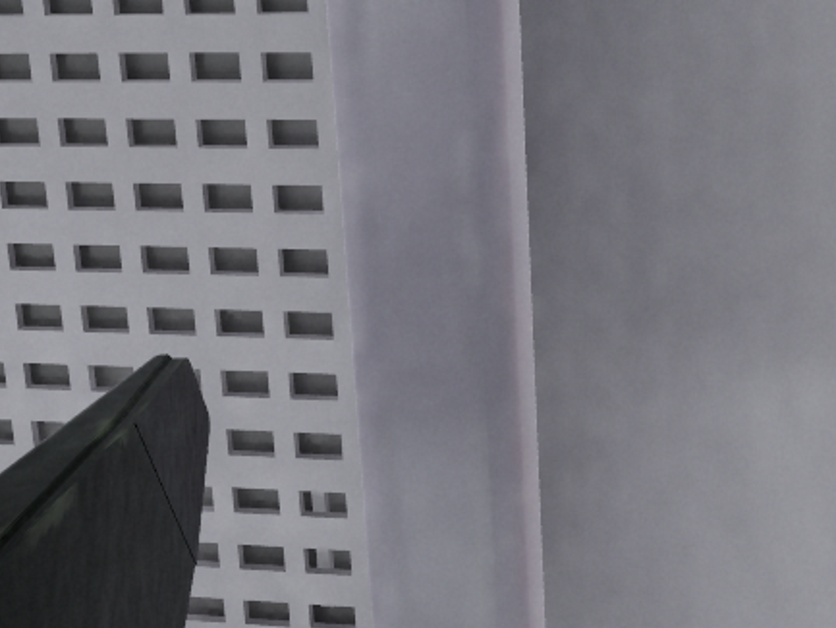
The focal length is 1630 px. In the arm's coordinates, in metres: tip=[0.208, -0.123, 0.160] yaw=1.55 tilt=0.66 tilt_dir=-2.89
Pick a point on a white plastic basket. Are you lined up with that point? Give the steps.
White plastic basket: at (419, 277)
Where the gripper would land if lowered vertically: (681, 53)
Offset right in the picture ≈ -0.014 m
Offset up in the picture ≈ -0.002 m
Picture right, in the arm's axes = (cos(yaw), sin(yaw)) = (cos(1.55), sin(1.55)) = (0.021, 1.000)
Picture up, in the arm's axes = (-sin(yaw), cos(yaw)) = (-1.000, 0.021)
Move = offset right × picture right + offset up × picture up = -0.014 × (0.021, 1.000) + (-0.002) × (-1.000, 0.021) = (0.002, -0.014) m
Goal = tip + move = (0.208, -0.123) + (0.002, -0.014) = (0.210, -0.137) m
Length of the move = √(0.002² + (-0.014)²) = 0.014 m
Lined up (within 0.02 m)? 0.014 < 0.02, so yes
